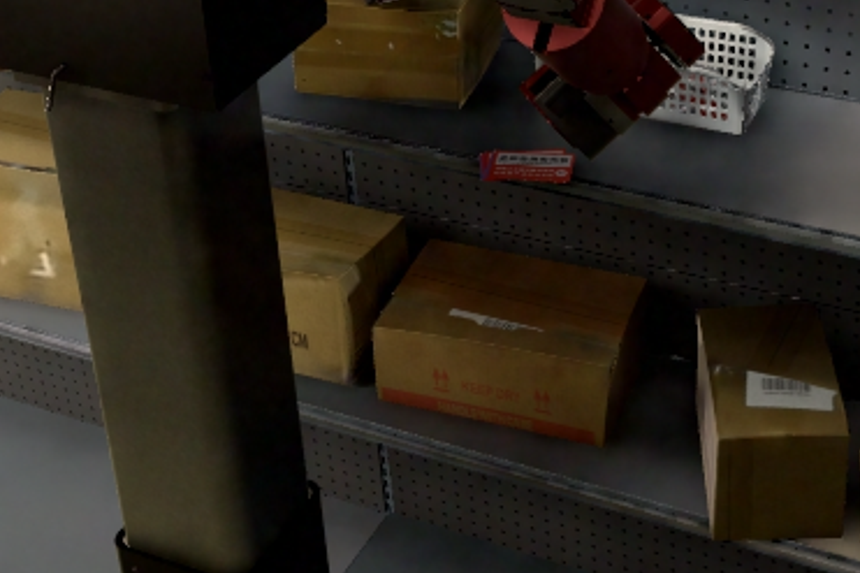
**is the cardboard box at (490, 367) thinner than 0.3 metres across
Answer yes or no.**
Yes.

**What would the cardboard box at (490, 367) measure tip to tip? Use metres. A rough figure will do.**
0.3 metres.

